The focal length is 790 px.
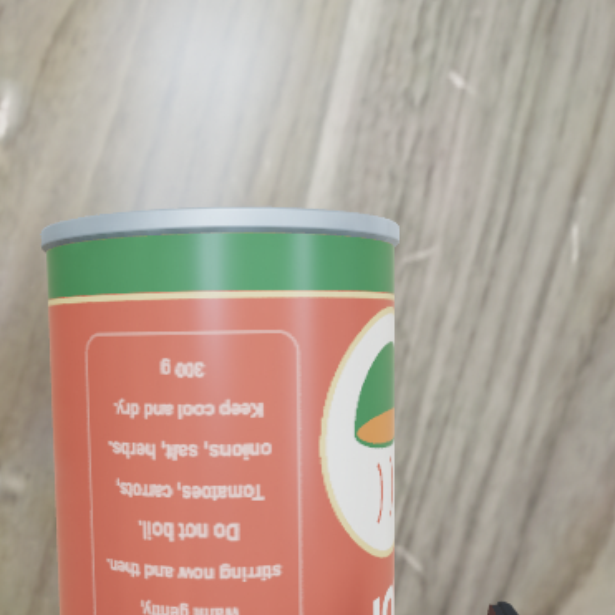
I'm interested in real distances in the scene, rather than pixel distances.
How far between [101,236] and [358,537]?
0.213ft

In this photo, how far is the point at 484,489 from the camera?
19.1 cm

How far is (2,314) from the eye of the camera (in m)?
0.182

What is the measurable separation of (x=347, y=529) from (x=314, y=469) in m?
0.013

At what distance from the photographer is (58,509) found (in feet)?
0.447

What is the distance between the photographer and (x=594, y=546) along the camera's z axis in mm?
194

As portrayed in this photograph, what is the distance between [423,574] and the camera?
0.190 m

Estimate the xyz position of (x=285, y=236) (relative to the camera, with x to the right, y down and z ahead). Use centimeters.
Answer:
(-0.4, -1.1, 12.4)

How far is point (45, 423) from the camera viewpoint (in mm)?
182

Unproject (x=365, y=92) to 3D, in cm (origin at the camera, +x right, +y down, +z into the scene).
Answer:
(1.3, -4.9, 19.1)

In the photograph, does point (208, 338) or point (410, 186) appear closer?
point (208, 338)

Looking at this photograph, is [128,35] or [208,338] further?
[128,35]

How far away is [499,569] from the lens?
0.191m

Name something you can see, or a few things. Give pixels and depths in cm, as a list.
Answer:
- soup can [257,392]: 12.1 cm

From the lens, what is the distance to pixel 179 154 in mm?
187

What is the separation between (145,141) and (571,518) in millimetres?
135

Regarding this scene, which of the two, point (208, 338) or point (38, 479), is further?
point (38, 479)

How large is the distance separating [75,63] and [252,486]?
115 mm
